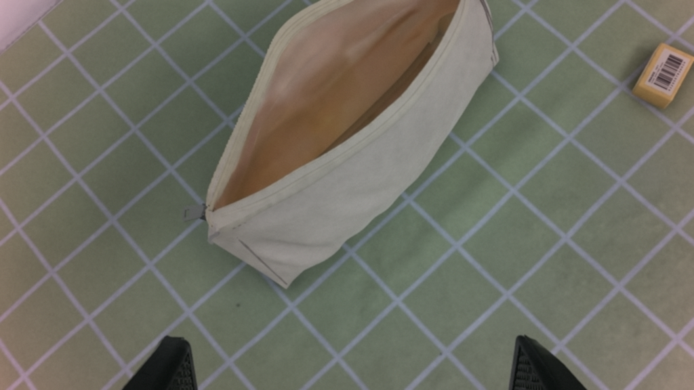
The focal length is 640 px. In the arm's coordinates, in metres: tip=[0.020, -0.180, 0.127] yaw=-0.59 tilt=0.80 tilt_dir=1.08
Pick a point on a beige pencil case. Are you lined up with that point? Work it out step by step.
Beige pencil case: at (282, 182)
Spot straight below the gripper: (388, 375)
Error right in the image: about -0.041 m
Error up in the image: about 0.082 m
Image right, in the arm's axes = (cos(yaw), sin(yaw)) = (cos(-0.59), sin(-0.59)) = (0.831, -0.556)
Image up, in the arm's axes = (-sin(yaw), cos(yaw)) = (0.556, 0.831)
Move = error right * image right + error up * image up = -0.041 * (0.831, -0.556) + 0.082 * (0.556, 0.831) = (0.012, 0.091) m
Target = tip + move = (0.020, -0.180) + (0.012, 0.091) = (0.032, -0.089) m
Length of the move = sqrt(0.012^2 + 0.091^2) = 0.092 m
Lined up (within 0.02 m)? 0.092 >= 0.02, so no
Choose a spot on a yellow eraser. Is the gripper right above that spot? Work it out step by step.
Yellow eraser: at (665, 77)
Spot straight below the gripper: (388, 375)
Error right in the image: about 0.168 m
Error up in the image: about 0.169 m
Image right, in the arm's axes = (cos(yaw), sin(yaw)) = (cos(-0.59), sin(-0.59)) = (0.831, -0.556)
Image up, in the arm's axes = (-sin(yaw), cos(yaw)) = (0.556, 0.831)
Move = error right * image right + error up * image up = 0.168 * (0.831, -0.556) + 0.169 * (0.556, 0.831) = (0.234, 0.047) m
Target = tip + move = (0.020, -0.180) + (0.234, 0.047) = (0.254, -0.133) m
Length of the move = sqrt(0.234^2 + 0.047^2) = 0.239 m
Lined up (within 0.02 m)? 0.239 >= 0.02, so no
